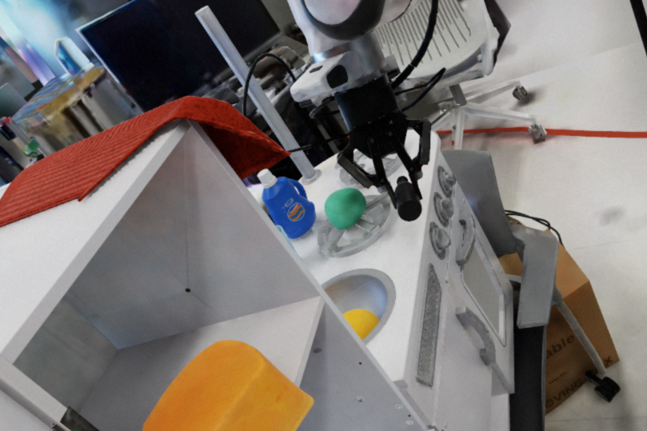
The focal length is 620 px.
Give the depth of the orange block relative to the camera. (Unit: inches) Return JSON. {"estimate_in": 18.3}
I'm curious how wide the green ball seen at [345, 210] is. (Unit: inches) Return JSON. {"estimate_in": 2.5}
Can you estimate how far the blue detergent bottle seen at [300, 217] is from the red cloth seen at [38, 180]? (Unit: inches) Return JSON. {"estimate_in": 20.4}
